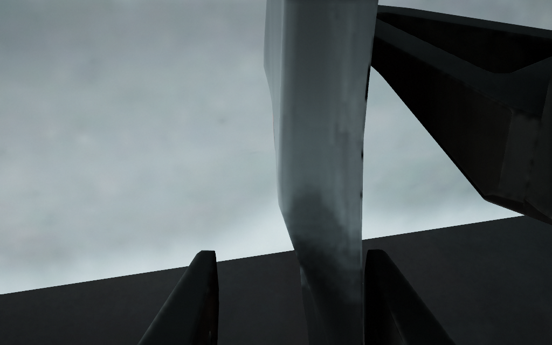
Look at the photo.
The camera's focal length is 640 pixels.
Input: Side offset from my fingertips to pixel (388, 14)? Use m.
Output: 0.026 m to the right.
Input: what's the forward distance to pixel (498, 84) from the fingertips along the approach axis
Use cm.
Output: About 1.7 cm.
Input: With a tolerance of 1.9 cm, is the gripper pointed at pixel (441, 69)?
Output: No.
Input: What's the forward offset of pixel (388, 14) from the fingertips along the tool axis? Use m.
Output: About 0.067 m.
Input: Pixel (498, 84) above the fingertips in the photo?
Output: Yes.
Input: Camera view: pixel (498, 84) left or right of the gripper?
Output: Right.
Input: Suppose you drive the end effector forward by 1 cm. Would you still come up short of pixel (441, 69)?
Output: Yes.
